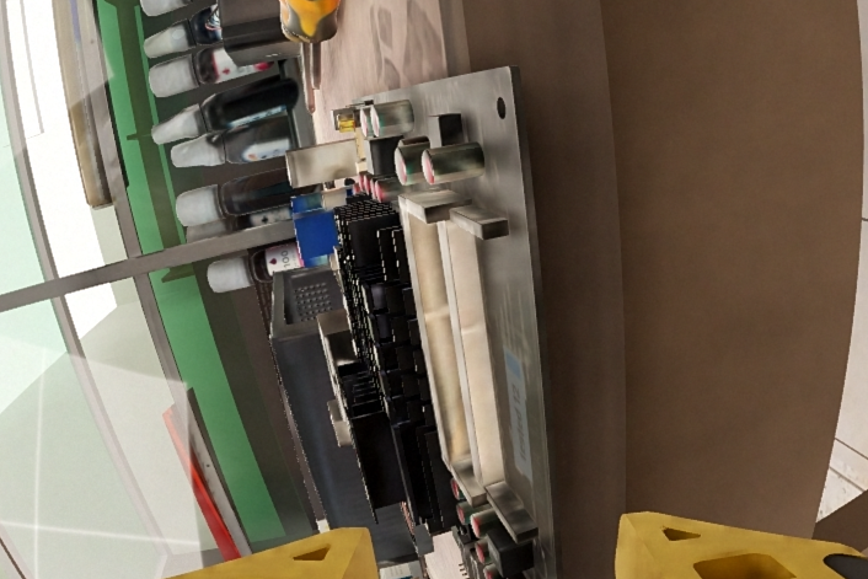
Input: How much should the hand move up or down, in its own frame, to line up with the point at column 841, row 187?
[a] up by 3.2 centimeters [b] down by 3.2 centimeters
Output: a
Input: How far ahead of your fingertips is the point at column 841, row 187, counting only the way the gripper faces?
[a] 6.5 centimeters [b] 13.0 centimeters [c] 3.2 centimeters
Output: b
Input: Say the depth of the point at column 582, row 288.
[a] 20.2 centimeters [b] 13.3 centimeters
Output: b
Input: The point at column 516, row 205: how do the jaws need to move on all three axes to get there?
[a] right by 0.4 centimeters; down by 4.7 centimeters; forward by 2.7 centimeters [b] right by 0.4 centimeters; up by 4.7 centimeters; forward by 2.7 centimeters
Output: b
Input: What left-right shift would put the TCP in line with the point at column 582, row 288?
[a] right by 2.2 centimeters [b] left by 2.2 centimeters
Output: a
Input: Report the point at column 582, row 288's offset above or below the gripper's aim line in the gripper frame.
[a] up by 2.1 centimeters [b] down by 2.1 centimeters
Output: a
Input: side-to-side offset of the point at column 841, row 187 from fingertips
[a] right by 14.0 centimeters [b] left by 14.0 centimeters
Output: a
